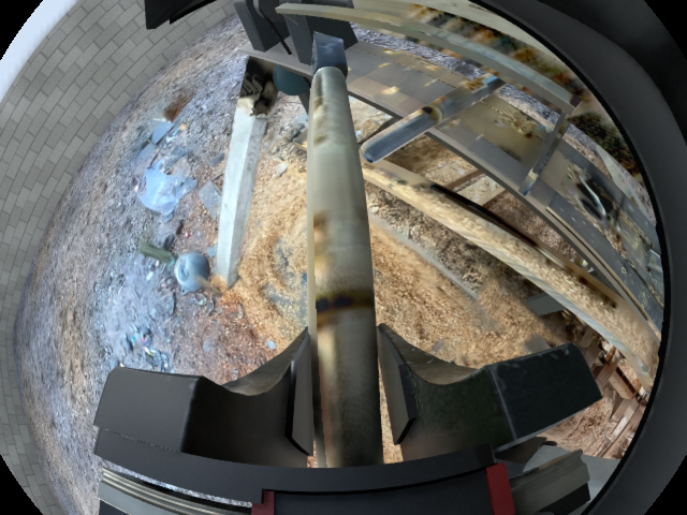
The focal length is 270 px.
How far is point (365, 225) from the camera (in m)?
0.143
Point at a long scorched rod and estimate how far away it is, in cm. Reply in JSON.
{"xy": [335, 438], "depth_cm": 10.0}
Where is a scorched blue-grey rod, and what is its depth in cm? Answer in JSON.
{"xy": [389, 135], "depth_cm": 35.3}
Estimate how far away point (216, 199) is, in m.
1.566
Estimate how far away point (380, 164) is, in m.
0.717
